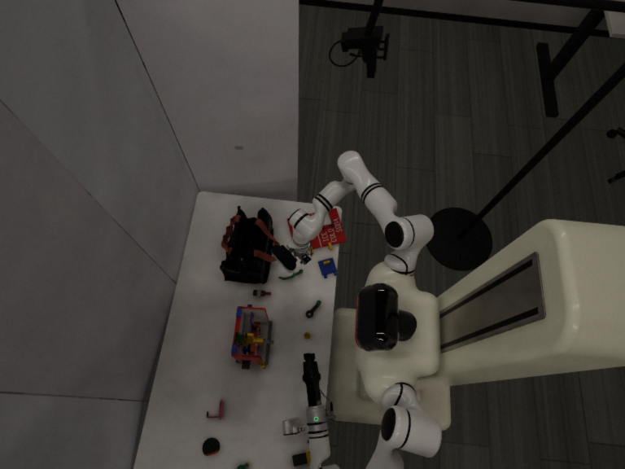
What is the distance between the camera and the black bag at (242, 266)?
approx. 1.43 m
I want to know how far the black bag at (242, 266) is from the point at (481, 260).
approx. 1.57 m
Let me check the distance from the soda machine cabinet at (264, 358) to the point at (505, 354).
approx. 0.92 m
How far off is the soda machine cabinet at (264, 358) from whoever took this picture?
approx. 1.45 m
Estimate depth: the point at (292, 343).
approx. 1.49 m
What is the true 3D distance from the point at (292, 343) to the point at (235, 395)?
approx. 0.26 m
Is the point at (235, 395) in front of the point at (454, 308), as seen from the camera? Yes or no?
no
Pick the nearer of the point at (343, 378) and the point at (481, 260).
the point at (343, 378)
